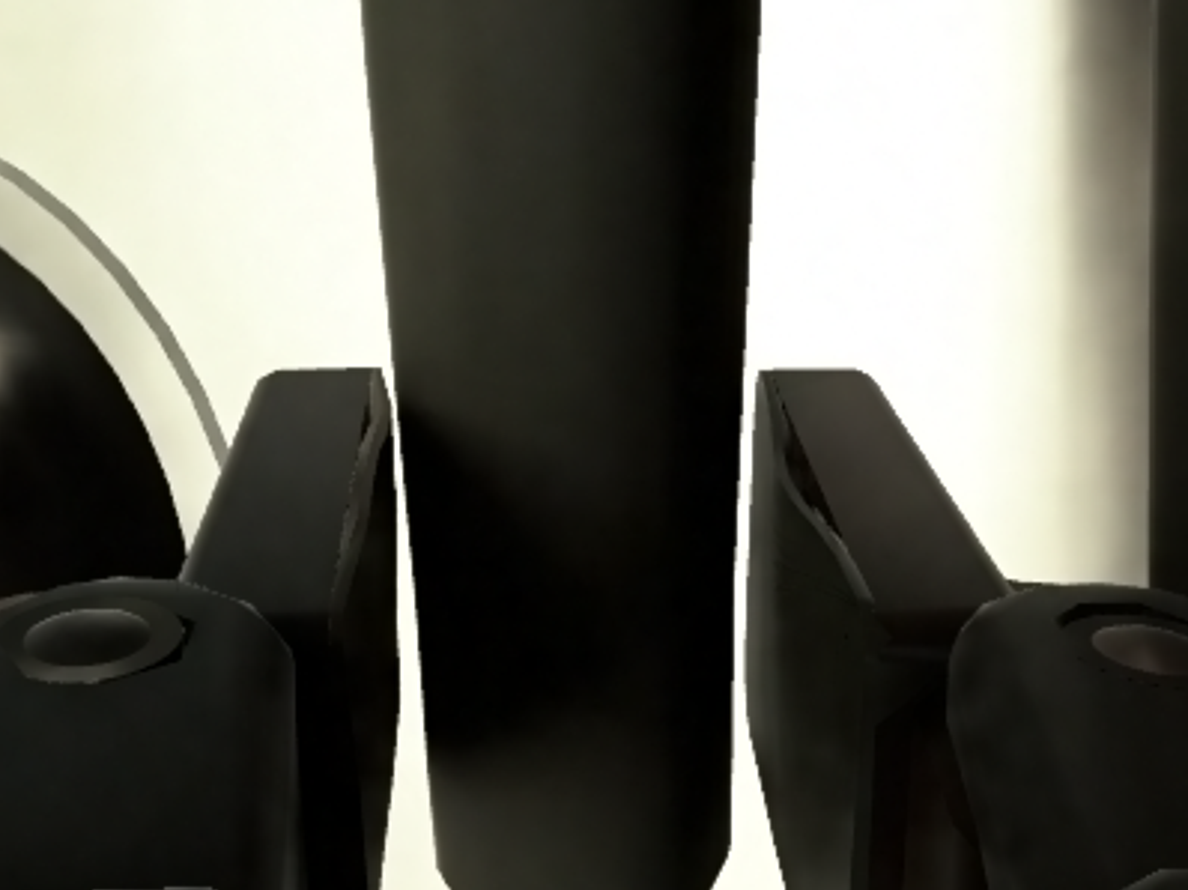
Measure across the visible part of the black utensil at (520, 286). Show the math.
True span: about 1.9 cm
Edge pixels: (385, 286), (748, 286)
Span in the image = 748 - 385 = 363 px
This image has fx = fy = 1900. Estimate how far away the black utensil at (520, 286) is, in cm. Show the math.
Depth = focal length * true span / span in the image = 1900 * 1.9 / 363 = 9.9 cm
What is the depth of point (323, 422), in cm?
9.5
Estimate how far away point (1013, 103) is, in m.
0.16
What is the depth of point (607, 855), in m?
0.10
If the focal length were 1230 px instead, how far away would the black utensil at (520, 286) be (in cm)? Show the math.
Depth = focal length * true span / span in the image = 1230 * 1.9 / 363 = 6.4 cm
